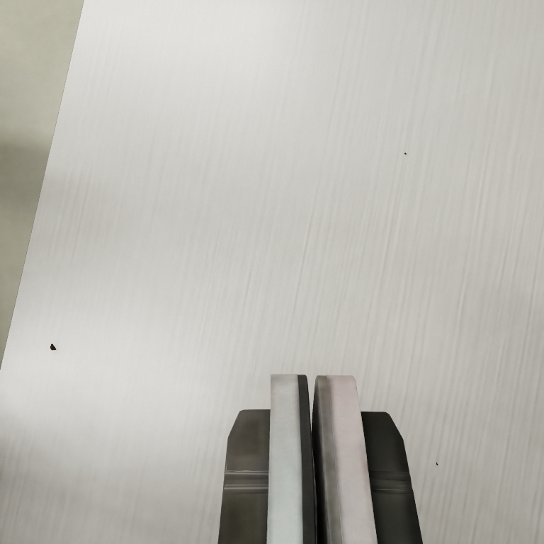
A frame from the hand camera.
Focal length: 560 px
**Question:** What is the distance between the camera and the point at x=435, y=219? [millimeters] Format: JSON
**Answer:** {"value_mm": 277}

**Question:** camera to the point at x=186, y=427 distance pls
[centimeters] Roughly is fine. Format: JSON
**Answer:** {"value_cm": 27}

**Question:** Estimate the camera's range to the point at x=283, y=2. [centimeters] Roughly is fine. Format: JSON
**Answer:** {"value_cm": 29}

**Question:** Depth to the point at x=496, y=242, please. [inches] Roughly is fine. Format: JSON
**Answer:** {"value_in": 11}

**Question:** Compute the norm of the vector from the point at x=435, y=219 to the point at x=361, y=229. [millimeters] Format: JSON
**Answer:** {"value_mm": 37}

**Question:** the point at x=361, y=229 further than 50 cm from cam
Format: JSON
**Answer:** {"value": false}

